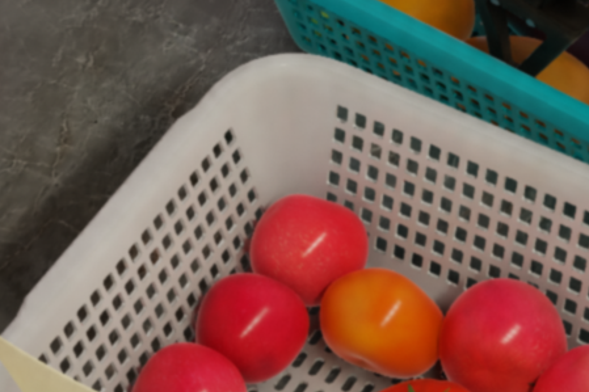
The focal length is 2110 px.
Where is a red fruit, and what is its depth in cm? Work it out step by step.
Pixel: (259, 349)
Endpoints: (210, 288), (294, 358)
Apparent size = sqrt((294 - 210)^2 + (358 - 288)^2) = 109 px
Actual size ≈ 5.3 cm
Depth = focal length * actual size / apparent size = 2110 * 5.3 / 109 = 102.6 cm
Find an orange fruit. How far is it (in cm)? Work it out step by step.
Pixel: (385, 304)
Endpoints: (321, 300), (439, 339)
Apparent size = sqrt((439 - 321)^2 + (339 - 300)^2) = 124 px
Actual size ≈ 6.0 cm
Depth = focal length * actual size / apparent size = 2110 * 6.0 / 124 = 102.1 cm
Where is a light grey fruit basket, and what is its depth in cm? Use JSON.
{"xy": [268, 91], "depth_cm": 103.9}
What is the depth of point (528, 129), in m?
1.095
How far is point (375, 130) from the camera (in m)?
1.152
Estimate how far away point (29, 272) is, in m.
1.097
